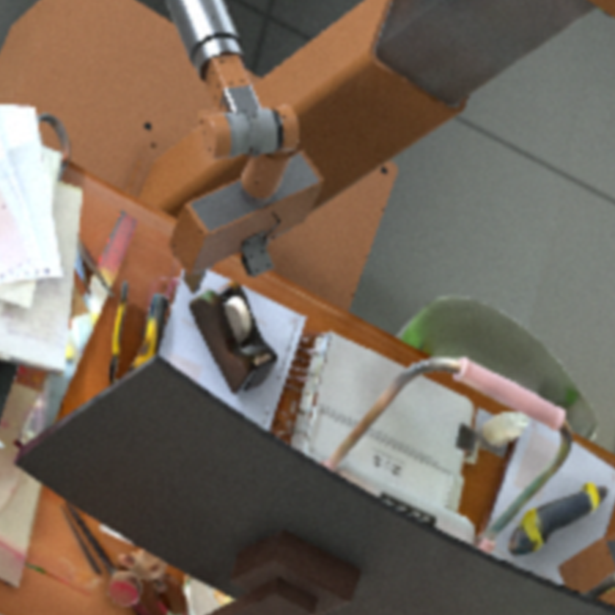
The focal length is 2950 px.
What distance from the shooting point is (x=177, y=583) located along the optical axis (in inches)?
127.04

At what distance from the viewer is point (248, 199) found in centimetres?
314.4

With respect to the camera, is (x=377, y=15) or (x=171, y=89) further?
(x=171, y=89)

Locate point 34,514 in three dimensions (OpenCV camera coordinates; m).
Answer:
(-0.294, 0.223, 3.184)

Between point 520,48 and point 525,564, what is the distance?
0.607 meters

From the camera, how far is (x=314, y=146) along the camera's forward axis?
12.001ft

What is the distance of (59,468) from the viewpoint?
3061 millimetres

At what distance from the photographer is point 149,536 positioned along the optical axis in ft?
10.222

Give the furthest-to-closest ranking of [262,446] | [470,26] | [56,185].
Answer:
1. [470,26]
2. [56,185]
3. [262,446]

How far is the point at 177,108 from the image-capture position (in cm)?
410.2

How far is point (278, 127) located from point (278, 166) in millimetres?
61

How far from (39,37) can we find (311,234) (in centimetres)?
47.2

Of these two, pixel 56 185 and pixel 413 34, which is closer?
pixel 56 185

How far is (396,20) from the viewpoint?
11.394 feet

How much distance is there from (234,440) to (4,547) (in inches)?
15.68

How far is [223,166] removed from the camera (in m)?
3.763

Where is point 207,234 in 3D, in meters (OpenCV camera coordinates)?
(-0.106, -0.077, 3.119)
